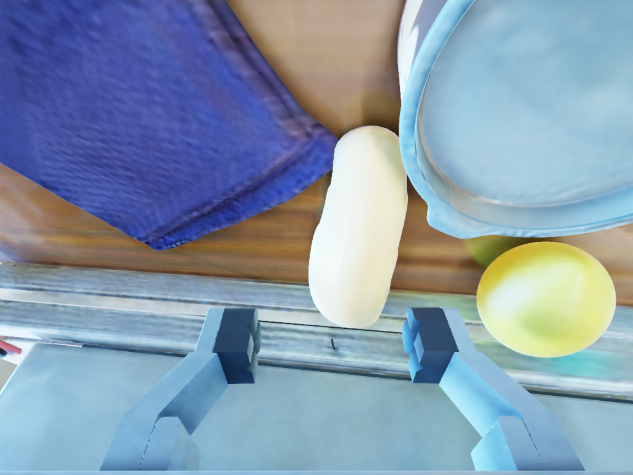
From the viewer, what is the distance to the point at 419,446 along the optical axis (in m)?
0.13

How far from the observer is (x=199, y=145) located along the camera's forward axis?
0.10m

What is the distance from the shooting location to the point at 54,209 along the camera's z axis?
146mm

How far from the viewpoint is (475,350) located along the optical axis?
8.8 cm

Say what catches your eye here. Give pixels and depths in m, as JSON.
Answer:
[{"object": "yellow lemon", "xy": [534, 297], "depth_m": 0.104}, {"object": "elongated toy food", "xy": [336, 260], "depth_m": 0.105}]

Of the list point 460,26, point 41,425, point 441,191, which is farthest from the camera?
point 41,425

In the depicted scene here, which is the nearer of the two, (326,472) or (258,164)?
(326,472)

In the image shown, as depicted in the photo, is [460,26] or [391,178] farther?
[391,178]

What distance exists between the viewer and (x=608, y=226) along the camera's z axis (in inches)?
2.81

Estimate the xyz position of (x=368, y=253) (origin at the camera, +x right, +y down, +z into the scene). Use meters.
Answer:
(0.016, 0.005, 0.099)

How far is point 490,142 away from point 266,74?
5.4cm

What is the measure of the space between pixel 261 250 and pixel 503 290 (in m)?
0.10

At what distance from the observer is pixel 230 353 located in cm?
8.9

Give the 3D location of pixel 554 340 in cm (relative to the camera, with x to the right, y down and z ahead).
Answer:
(7.8, 3.4, 10.6)

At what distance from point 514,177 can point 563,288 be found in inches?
2.00

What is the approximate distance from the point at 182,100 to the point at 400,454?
15.0 cm

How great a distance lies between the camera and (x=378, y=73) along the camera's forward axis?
0.272ft

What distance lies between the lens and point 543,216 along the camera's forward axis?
0.08 m
